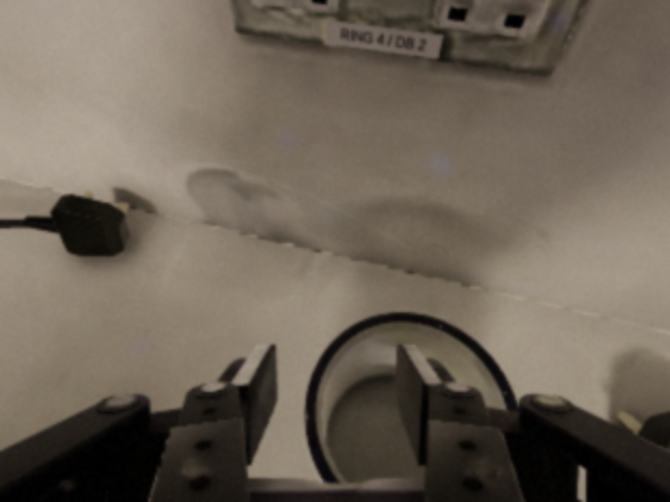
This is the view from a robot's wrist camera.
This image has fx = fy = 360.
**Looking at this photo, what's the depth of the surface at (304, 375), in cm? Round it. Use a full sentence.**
From the viewpoint of this photo, the surface at (304, 375) is 25 cm away.

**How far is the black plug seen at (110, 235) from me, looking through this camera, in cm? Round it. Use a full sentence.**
The black plug seen at (110, 235) has a depth from the camera of 29 cm.

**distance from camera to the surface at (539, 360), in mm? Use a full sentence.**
The estimated depth of the surface at (539, 360) from the camera is 252 mm.

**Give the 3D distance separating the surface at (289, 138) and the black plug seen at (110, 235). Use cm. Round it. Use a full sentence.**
The surface at (289, 138) and the black plug seen at (110, 235) sit about 17 cm from each other.

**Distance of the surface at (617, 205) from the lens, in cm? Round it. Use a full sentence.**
The surface at (617, 205) lies at roughly 20 cm from the camera.

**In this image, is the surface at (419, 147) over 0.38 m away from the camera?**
No.

